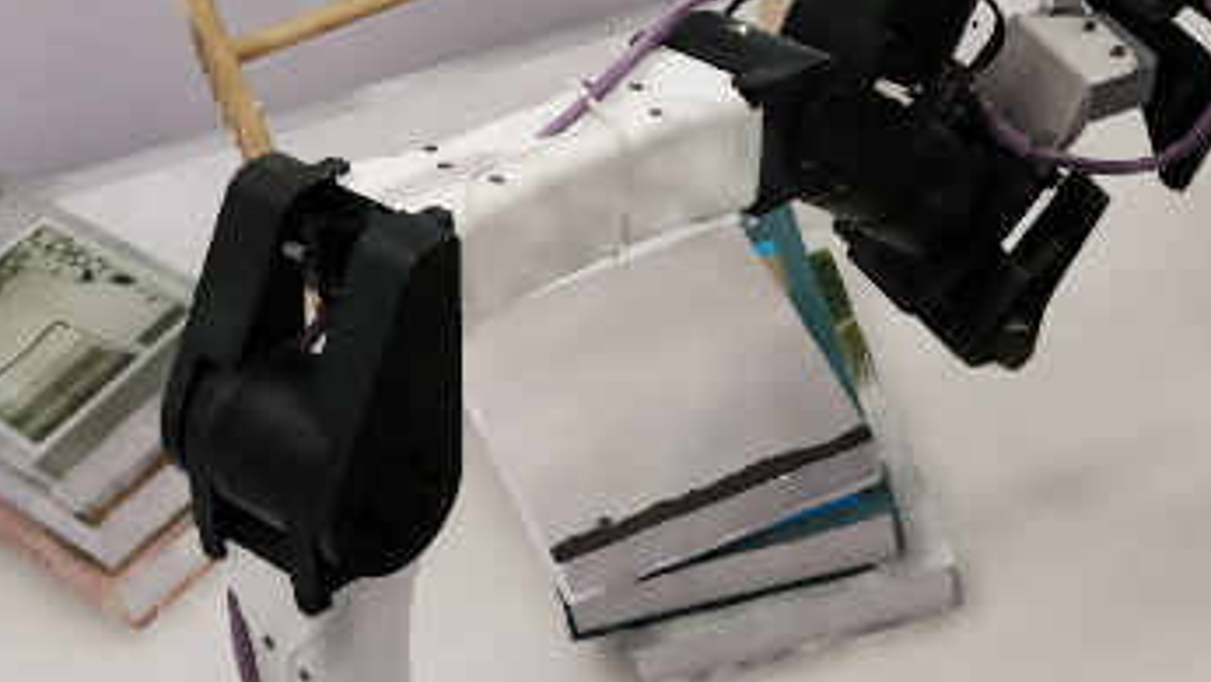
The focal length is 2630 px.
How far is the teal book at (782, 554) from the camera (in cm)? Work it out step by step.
Actual size ≈ 17.5 cm
Edges: (570, 632), (899, 512)
Size in pixels = √((899 - 570)² + (632 - 512)²) = 350 px
Distance from the camera = focal length × actual size / size in pixels = 2630 × 17.5 / 350 = 131.5 cm
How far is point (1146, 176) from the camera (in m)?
1.548
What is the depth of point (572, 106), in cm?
97.6
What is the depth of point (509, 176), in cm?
94.1
